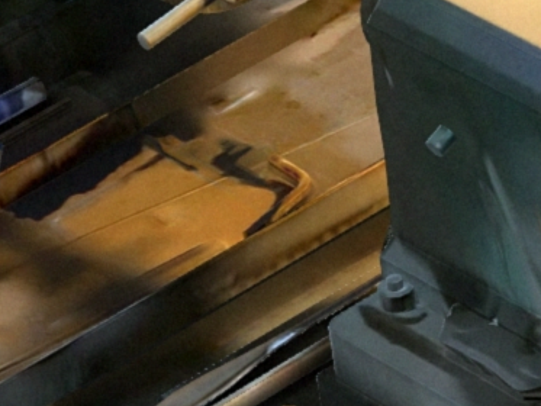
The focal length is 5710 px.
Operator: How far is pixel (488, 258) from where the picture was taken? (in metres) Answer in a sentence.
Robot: The camera sees pixel (488, 258) at a depth of 3.28 m.
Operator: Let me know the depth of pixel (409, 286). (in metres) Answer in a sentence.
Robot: Seen from the camera, pixel (409, 286) lies at a depth of 3.33 m.
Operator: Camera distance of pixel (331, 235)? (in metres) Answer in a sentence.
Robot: The picture puts pixel (331, 235) at a depth of 3.51 m.
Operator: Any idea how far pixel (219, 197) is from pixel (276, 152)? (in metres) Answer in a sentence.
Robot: A straight line from pixel (219, 197) to pixel (276, 152) would be 0.06 m long.
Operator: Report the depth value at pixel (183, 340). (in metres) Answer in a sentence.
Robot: The scene depth at pixel (183, 340) is 3.50 m.
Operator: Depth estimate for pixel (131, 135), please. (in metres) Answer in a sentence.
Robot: Relative to the camera, pixel (131, 135) sits at a depth of 3.61 m.
